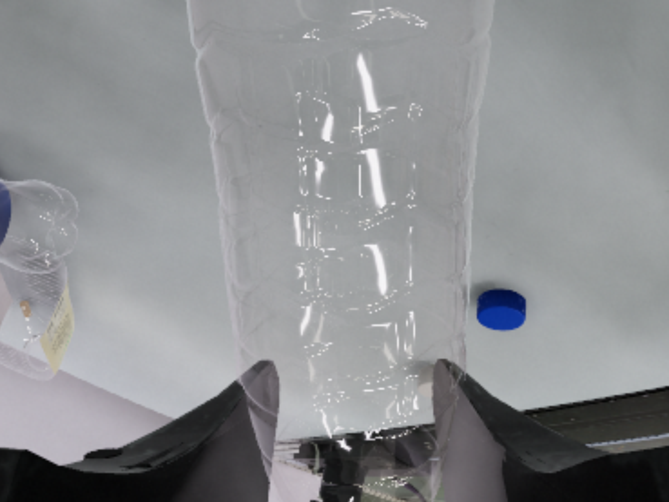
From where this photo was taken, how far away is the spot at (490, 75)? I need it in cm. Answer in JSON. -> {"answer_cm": 16.6}
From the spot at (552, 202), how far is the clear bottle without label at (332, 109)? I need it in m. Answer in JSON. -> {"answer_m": 0.167}
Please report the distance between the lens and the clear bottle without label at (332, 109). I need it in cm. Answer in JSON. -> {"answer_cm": 7.2}
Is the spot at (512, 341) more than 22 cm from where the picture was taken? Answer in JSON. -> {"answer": true}
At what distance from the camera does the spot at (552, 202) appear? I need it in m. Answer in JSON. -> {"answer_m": 0.206}
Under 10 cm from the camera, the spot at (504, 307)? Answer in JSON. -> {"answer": false}
